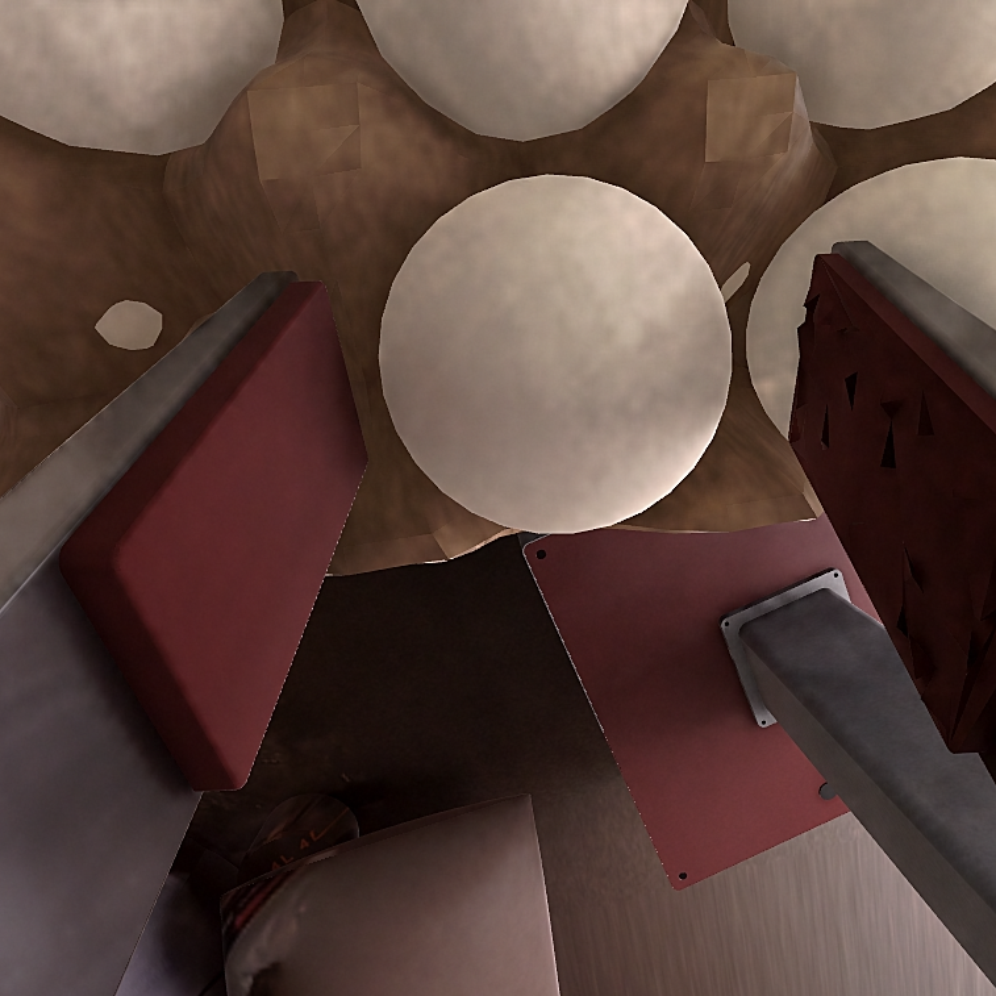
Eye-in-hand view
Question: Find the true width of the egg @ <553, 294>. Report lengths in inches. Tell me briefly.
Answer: It's about 1.5 inches across.

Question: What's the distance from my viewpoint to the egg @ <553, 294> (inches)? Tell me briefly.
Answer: The egg @ <553, 294> sits about 2.6 inches away.

